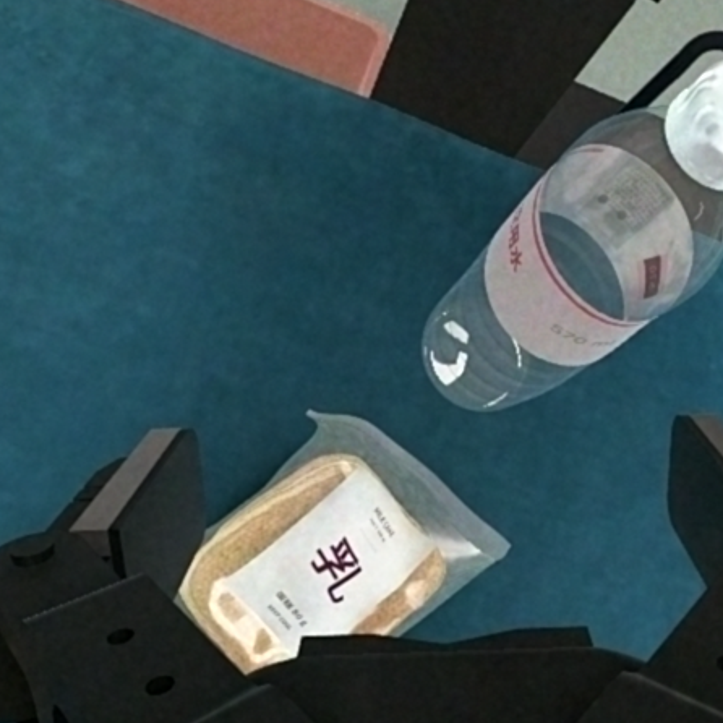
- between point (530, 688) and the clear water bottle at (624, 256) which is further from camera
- the clear water bottle at (624, 256)
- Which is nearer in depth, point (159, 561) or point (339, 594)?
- point (159, 561)
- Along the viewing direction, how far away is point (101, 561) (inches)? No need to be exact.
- approx. 4 inches
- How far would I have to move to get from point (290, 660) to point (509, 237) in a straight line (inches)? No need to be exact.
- approx. 9 inches
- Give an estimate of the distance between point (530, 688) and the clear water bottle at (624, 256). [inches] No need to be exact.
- approx. 7 inches
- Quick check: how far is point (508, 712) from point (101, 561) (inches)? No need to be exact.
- approx. 2 inches
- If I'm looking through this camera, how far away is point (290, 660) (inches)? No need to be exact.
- approx. 3 inches
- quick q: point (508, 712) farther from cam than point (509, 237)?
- no
